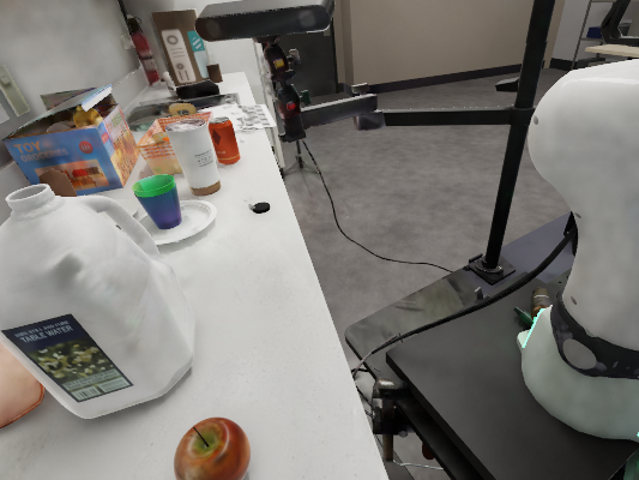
<question>Is the spot at 264,114 nearer the camera than the blue cup located at 172,217 is?</question>
<answer>No.</answer>
<question>Give me the depth of the red soda can located at 230,148. Tell me briefly.</question>
<answer>I'd estimate 986 mm.</answer>
<question>At what distance from the camera does the white tumbler located at 181,133 appear? Tell me briefly.</question>
<answer>770 mm from the camera.</answer>
<question>Give me the depth of the spot at 375,376. Tell me briefly.</question>
<answer>That's 553 mm.</answer>
<question>What depth would a depth sensor at the camera report for the white plastic jug located at 136,330? Tell me briefly.</question>
<answer>Close to 364 mm.</answer>
<question>Please determine how far apart the white tumbler located at 181,133 and the spot at 589,148 are. Tell me briefly.</question>
<answer>Roughly 735 mm in a straight line.</answer>
